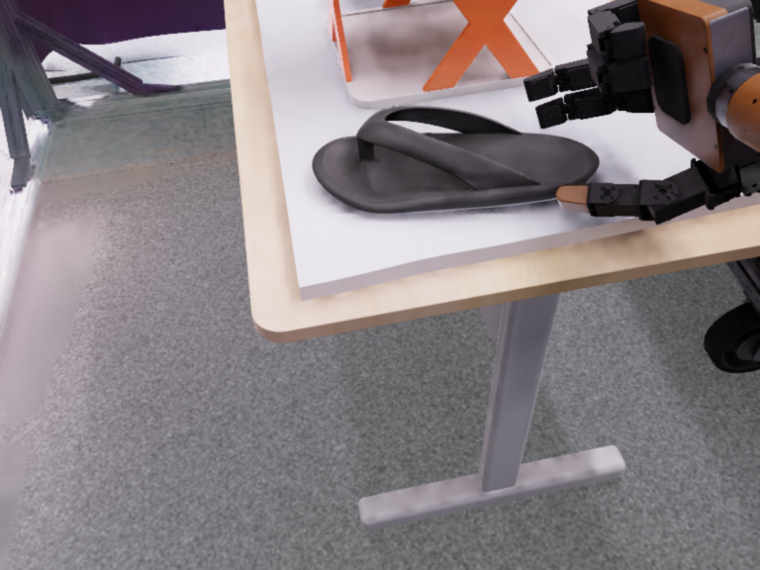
**Question:** how long is the thing, the black flip flop near (388, 175)
a. 28 cm
b. 20 cm
**Answer:** a.

**Question:** What is the depth value of the black flip flop near (388, 175)?
a. 66 cm
b. 145 cm
**Answer:** a.

